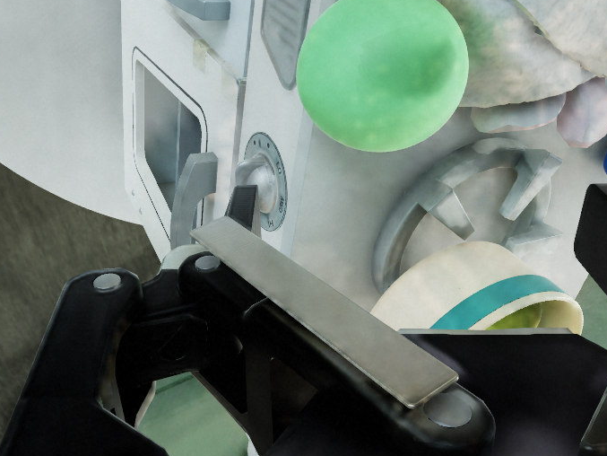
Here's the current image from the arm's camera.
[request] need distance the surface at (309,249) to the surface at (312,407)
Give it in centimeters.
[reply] ~24.7 centimeters
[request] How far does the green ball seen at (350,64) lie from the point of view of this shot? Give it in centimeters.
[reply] ~21.6 centimeters
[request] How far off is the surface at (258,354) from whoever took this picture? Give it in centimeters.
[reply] ~9.9 centimeters
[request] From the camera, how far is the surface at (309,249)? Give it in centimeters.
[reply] ~33.6 centimeters
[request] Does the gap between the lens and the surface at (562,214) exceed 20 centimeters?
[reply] yep
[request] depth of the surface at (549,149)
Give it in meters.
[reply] ~0.388 meters
